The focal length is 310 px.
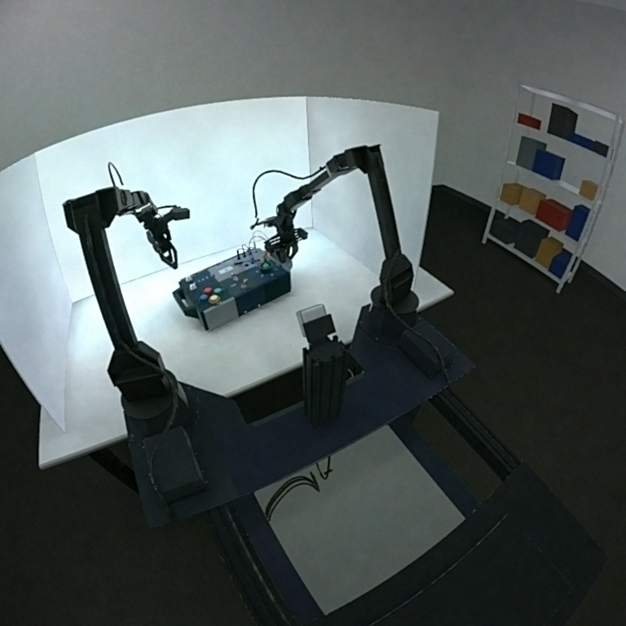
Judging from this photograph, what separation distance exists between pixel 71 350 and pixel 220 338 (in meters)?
0.540

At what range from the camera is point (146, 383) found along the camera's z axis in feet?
1.576

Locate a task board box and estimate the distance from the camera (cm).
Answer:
[204, 290], 90.7 cm

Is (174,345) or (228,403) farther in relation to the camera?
(174,345)

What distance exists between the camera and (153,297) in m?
1.023

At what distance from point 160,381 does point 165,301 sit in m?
0.596

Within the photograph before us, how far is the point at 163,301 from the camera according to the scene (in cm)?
100.9

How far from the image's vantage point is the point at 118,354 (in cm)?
44.5

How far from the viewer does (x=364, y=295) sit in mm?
1037

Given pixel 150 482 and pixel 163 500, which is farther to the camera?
pixel 150 482

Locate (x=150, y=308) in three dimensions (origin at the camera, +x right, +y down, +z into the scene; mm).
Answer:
(-564, -16, 978)

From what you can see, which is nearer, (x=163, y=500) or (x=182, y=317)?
(x=163, y=500)

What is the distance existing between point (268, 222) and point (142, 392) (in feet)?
2.219

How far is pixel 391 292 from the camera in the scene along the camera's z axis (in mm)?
681

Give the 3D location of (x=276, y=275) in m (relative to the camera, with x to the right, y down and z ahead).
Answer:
(-0.114, -0.119, 0.971)

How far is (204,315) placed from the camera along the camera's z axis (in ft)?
2.809

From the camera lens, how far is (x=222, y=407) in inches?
22.99

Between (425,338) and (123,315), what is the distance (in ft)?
1.903
